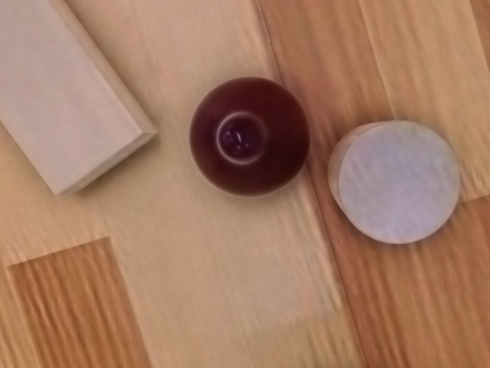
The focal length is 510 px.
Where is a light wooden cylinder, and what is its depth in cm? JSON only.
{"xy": [405, 170], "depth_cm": 11.9}
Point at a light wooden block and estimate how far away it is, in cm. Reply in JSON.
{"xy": [65, 84], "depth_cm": 13.1}
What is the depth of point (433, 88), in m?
0.148
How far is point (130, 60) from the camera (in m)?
0.146
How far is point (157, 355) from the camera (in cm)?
15.1
